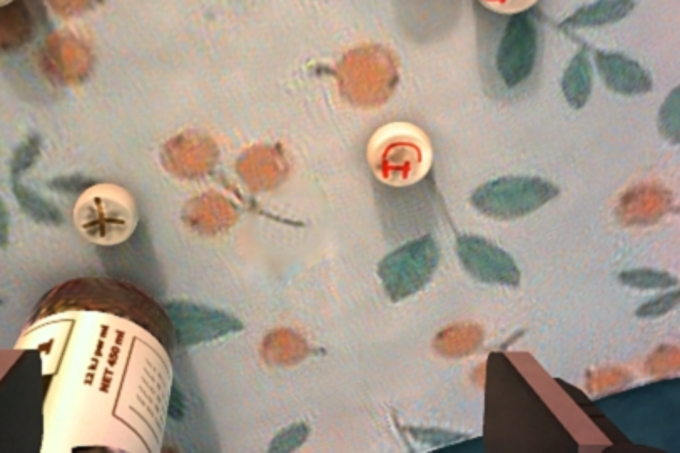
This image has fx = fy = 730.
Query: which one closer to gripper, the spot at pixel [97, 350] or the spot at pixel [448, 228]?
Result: The spot at pixel [97, 350]
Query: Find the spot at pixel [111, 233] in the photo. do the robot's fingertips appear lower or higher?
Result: Lower
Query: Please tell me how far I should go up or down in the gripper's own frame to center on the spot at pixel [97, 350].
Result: Down: 4.0 cm
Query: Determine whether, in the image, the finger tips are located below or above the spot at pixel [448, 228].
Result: Below
